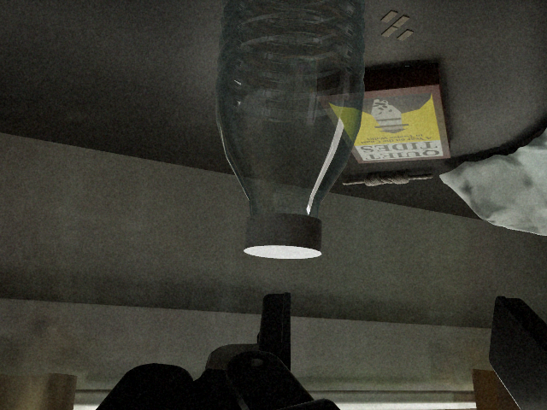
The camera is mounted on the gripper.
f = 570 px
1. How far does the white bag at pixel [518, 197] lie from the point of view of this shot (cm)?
About 66.2 cm.
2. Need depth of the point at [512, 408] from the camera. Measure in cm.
Roughly 125.1 cm.
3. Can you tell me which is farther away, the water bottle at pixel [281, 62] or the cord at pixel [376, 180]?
That's the cord.
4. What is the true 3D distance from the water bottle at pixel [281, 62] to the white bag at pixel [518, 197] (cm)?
About 54.3 cm.
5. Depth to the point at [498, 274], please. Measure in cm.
Roughly 148.4 cm.
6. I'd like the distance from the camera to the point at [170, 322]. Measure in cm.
103.8 cm.
